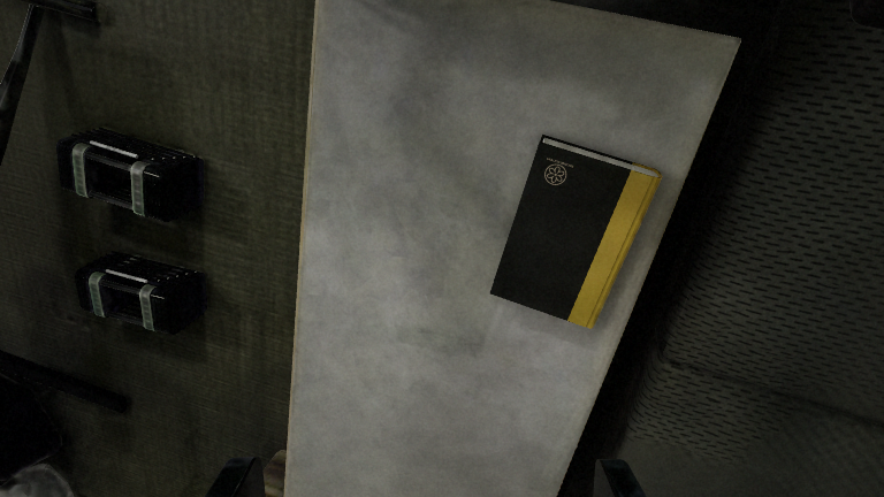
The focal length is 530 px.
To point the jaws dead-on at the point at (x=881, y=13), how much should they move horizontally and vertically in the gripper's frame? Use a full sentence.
The alignment correction needed for the point at (x=881, y=13) in the gripper's own frame is 6.0 in right and 4.9 in up.

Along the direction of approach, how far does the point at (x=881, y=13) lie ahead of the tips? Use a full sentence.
To be level with the point at (x=881, y=13), the gripper must still advance 2.7 in.

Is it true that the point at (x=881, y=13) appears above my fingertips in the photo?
Yes.

